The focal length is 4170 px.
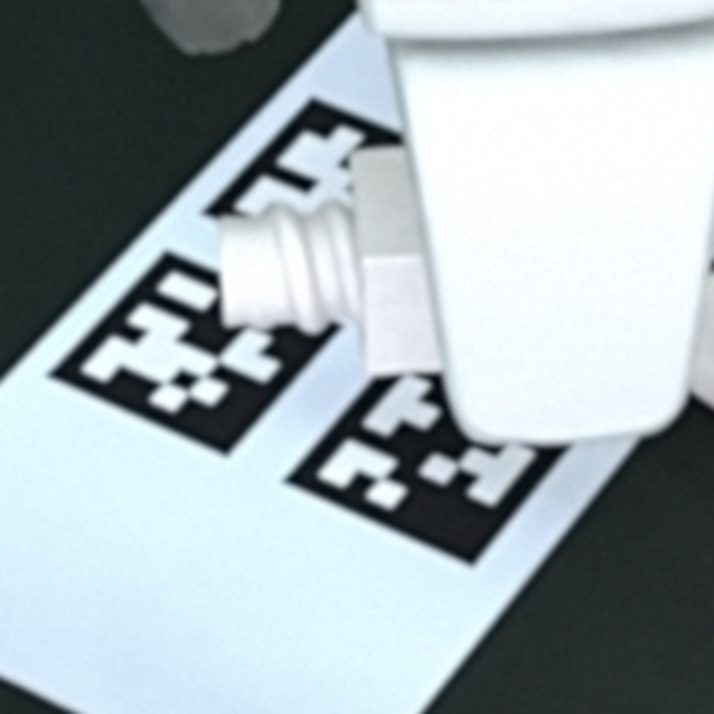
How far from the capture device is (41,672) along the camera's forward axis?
83.5 cm

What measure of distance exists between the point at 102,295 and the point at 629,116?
29.9cm

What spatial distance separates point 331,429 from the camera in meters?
0.883

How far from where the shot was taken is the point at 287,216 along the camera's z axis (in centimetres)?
76.4

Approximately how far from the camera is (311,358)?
35.34 inches

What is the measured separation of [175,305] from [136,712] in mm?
117

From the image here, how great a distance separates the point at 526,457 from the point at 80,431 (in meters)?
0.095

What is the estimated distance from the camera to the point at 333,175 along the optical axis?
939mm

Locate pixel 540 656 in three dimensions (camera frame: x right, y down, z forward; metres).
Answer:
(0.037, 0.060, 0.837)

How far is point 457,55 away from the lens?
631 millimetres

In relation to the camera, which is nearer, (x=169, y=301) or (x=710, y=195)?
(x=710, y=195)

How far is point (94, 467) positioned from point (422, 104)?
261mm

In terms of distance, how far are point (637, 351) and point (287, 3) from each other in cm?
34.7

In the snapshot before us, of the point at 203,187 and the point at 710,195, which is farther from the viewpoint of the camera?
the point at 203,187

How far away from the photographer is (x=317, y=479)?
0.872 metres

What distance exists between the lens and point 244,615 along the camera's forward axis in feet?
2.773

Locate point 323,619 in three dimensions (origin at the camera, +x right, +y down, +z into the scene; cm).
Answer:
(-0.7, 5.3, 84.4)

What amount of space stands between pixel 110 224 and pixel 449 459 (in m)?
0.105

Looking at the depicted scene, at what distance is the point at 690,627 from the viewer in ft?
2.764

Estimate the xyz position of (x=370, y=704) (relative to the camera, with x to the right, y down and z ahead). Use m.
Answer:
(0.003, 0.069, 0.828)
